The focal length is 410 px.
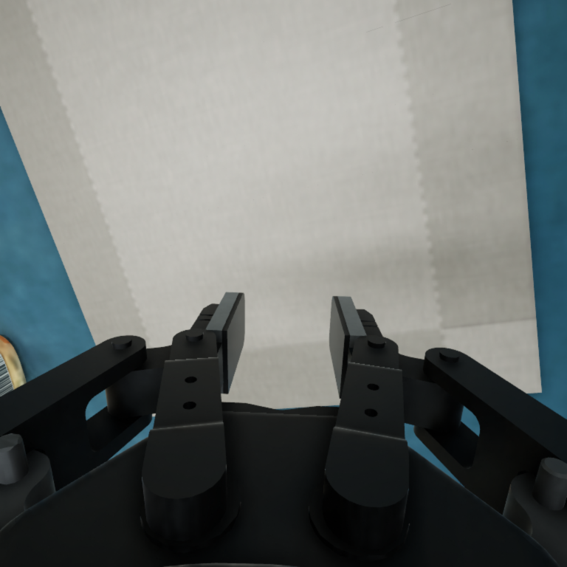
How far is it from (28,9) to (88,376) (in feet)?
0.843

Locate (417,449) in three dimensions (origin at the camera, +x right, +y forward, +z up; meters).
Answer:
(0.091, 0.278, -0.113)

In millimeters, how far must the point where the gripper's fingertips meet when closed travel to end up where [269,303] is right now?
112

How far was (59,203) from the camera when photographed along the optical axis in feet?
0.919

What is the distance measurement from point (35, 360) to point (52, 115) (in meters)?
0.197

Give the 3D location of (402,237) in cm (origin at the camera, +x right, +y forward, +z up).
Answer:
(6.8, 23.2, 2.6)

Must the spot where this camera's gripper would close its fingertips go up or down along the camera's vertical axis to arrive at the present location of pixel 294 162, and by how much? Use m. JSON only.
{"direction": "up", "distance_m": 0.084}

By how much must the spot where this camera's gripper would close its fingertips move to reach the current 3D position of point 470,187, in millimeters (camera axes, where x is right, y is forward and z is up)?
(97, 61, 66)

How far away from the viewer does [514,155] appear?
0.676 feet

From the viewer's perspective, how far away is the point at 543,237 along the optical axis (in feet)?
0.713

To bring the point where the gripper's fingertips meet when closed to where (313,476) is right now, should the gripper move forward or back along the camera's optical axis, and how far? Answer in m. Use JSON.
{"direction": "back", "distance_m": 0.085}

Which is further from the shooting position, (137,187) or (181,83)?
(137,187)

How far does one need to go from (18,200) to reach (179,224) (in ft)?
0.412

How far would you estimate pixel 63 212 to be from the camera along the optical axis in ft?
0.924

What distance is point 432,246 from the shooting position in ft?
0.755

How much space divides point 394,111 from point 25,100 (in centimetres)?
22.9

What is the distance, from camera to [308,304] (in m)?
0.260

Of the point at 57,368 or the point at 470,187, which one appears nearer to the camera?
the point at 57,368

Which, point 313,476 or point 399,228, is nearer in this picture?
point 313,476

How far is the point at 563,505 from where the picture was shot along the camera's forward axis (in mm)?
72

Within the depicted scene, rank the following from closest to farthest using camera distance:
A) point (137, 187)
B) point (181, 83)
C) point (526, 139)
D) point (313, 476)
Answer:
point (313, 476), point (526, 139), point (181, 83), point (137, 187)

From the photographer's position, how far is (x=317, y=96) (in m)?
0.219

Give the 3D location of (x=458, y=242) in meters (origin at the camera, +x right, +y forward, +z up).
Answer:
(0.096, 0.226, 0.023)

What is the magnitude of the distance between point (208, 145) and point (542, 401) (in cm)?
25.2

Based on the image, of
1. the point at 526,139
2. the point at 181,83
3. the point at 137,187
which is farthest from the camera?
the point at 137,187

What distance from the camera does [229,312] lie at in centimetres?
13.6

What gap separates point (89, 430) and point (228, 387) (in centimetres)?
4.1
